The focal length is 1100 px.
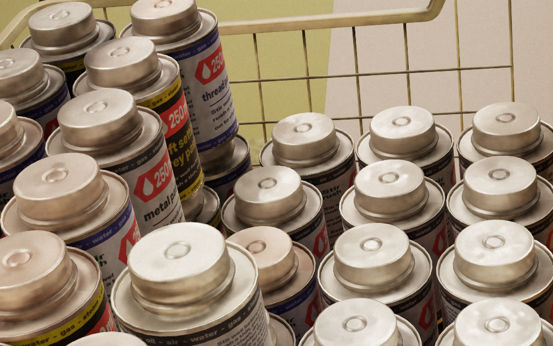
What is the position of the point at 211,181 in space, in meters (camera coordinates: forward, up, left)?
(0.741, -0.006, 0.043)

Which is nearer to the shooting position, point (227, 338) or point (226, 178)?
point (227, 338)

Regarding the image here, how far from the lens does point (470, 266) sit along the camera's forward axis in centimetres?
59.0

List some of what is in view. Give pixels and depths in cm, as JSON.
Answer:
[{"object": "wire basket", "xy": [292, 23], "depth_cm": 81.3}]

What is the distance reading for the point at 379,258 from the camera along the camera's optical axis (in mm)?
603

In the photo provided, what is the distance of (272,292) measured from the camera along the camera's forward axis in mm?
623

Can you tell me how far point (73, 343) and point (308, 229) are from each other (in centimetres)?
27.1

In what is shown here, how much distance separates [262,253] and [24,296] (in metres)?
0.18

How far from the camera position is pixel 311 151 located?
0.72 meters

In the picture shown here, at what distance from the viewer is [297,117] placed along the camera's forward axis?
2.466ft

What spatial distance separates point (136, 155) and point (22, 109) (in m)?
0.10

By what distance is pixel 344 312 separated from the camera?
569mm

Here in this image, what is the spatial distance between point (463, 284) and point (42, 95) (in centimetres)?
27.3

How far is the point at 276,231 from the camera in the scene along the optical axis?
2.103 feet

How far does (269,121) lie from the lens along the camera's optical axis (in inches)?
33.21

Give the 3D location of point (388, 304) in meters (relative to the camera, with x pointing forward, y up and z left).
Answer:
(0.597, -0.071, -0.060)

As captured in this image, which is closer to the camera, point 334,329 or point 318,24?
point 334,329

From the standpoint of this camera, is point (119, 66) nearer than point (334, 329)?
No
